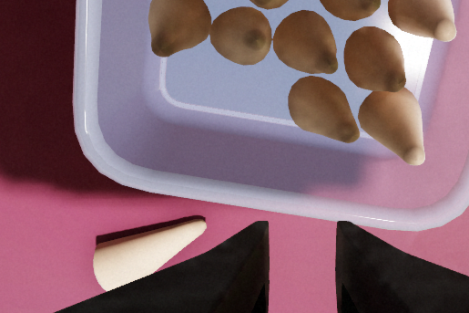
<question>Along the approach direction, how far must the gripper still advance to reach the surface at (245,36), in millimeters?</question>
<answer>27mm.</answer>
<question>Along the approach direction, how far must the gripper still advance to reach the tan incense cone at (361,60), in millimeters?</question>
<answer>44mm.</answer>
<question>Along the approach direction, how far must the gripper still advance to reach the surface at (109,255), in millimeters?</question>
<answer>53mm.</answer>
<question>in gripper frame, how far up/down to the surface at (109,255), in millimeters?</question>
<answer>Down: 37mm.</answer>
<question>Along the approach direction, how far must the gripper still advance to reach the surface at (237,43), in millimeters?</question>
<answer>34mm.</answer>
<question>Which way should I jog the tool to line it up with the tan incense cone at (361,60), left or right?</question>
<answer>Right.</answer>
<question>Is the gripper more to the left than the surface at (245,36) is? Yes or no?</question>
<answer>No.</answer>
